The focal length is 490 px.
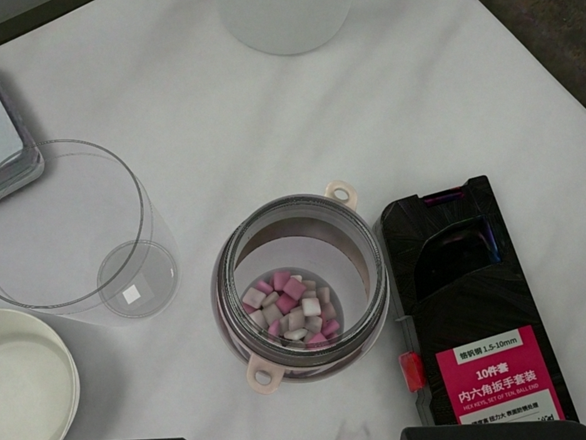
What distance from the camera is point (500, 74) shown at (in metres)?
0.451

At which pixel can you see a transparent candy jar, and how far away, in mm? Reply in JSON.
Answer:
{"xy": [284, 245], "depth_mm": 313}

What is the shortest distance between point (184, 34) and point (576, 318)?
1.351ft

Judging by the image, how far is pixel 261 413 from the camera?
35.6 centimetres

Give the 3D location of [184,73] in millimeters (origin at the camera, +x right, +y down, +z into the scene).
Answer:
(-97, -131, 438)

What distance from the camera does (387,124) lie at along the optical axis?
1.413 feet

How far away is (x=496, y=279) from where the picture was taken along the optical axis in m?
0.356

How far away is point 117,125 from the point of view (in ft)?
1.379

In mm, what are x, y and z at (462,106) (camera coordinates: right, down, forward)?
(152, -102, 439)

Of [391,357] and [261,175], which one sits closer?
[391,357]

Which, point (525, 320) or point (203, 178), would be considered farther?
point (203, 178)

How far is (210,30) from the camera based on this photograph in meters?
0.453

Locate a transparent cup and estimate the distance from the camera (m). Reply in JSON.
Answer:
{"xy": [32, 250], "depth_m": 0.298}

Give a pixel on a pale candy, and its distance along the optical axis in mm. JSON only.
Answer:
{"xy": [255, 297], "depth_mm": 364}

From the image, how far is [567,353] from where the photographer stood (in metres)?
0.377

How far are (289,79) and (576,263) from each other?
287mm

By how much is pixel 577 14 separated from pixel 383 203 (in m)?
1.322

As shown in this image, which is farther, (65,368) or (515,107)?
(515,107)

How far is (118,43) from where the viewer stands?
44.5 centimetres

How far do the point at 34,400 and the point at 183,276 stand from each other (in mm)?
134
